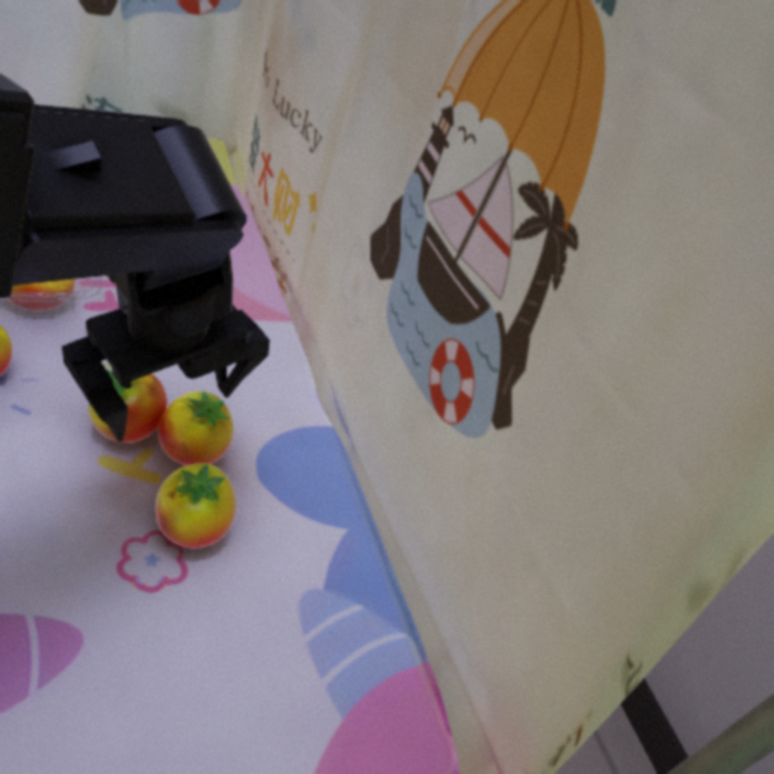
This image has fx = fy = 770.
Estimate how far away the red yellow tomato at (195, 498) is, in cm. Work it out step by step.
Physical span ≈ 7.2 cm
Endpoints: (195, 464), (195, 548)
Apparent span = 548 - 464 = 84 px
Distance = focal length × physical span / apparent span = 770 × 7.2 / 84 = 66.0 cm
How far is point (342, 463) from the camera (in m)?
0.796
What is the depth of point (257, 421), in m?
0.808
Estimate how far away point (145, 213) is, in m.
0.396
